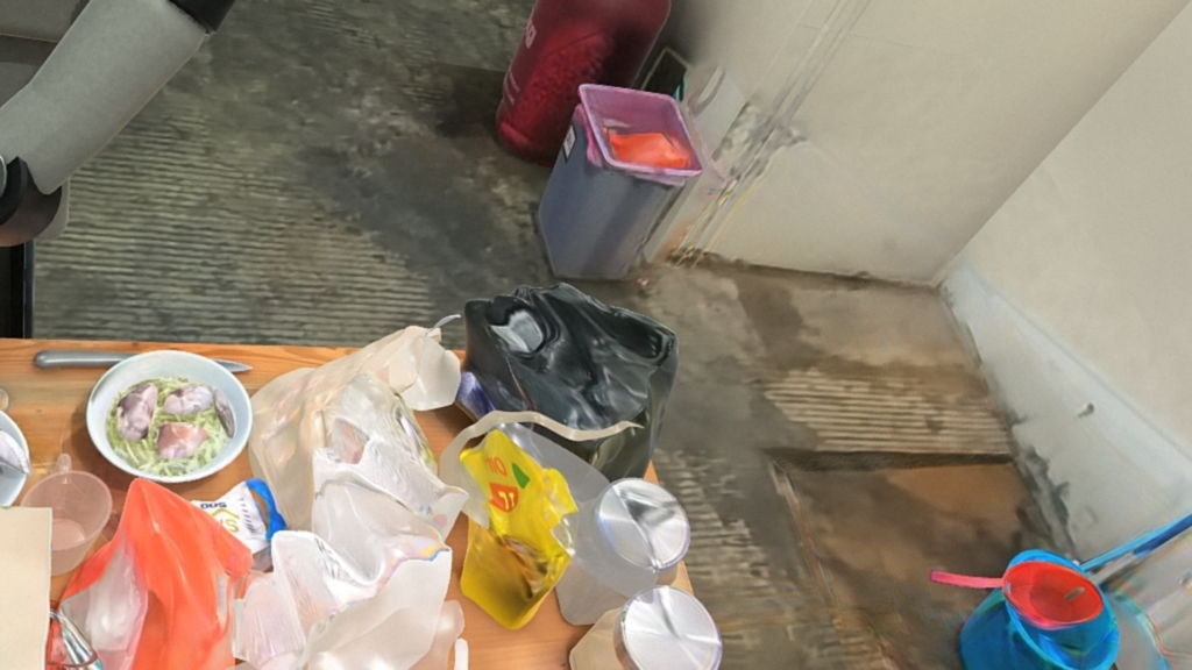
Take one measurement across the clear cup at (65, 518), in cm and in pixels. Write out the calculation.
Physical span ≈ 7.5 cm
Opposite edges: (30, 487), (93, 543)
Apparent span = √((93 - 30)² + (543 - 487)²) = 84 px
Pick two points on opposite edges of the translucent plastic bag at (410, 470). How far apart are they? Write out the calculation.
Physical span ≈ 14.5 cm
Opposite edges: (331, 433), (467, 498)
Apparent span = √((467 - 331)² + (498 - 433)²) = 151 px
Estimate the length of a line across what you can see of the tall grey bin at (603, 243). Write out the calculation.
Physical span ≈ 27.8 cm
Opposite edges: (550, 176), (647, 243)
Apparent span = √((647 - 550)² + (243 - 176)²) = 118 px
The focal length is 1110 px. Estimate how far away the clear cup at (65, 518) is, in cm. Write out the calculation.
Depth = focal length · physical span / apparent span = 1110 · 7.5 / 84 = 99.1 cm
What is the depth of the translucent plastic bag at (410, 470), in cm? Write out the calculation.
Depth = focal length · physical span / apparent span = 1110 · 14.5 / 151 = 106.6 cm
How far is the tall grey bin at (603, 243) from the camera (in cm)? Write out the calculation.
Depth = focal length · physical span / apparent span = 1110 · 27.8 / 118 = 261.5 cm
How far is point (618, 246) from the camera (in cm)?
257.3
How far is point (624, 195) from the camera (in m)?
2.424
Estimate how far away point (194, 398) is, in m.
1.157
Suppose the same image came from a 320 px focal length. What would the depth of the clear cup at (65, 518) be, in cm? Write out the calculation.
Depth = focal length · physical span / apparent span = 320 · 7.5 / 84 = 28.6 cm
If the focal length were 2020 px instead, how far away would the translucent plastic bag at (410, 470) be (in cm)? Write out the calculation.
Depth = focal length · physical span / apparent span = 2020 · 14.5 / 151 = 194.0 cm
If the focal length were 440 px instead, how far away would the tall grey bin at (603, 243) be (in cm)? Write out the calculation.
Depth = focal length · physical span / apparent span = 440 · 27.8 / 118 = 103.7 cm
